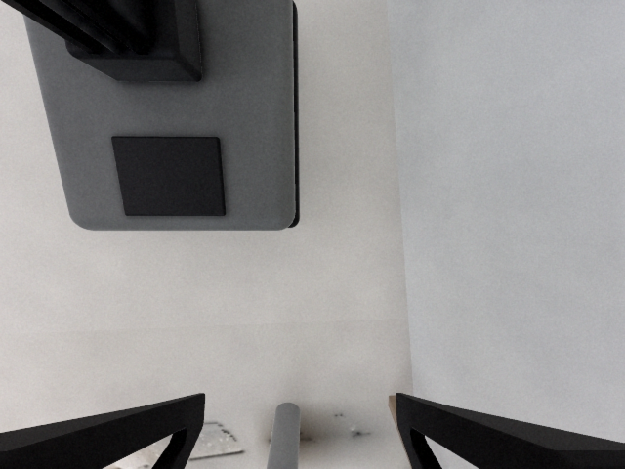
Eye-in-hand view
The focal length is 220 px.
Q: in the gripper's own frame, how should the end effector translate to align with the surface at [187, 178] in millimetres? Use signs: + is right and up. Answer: (-237, 233)
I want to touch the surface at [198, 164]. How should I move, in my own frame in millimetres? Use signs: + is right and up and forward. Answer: (-211, 256, 283)
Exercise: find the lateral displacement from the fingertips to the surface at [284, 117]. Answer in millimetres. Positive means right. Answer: -48
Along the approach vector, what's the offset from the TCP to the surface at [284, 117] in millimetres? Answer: 270
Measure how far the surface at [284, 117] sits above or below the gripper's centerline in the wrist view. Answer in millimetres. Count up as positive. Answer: 345
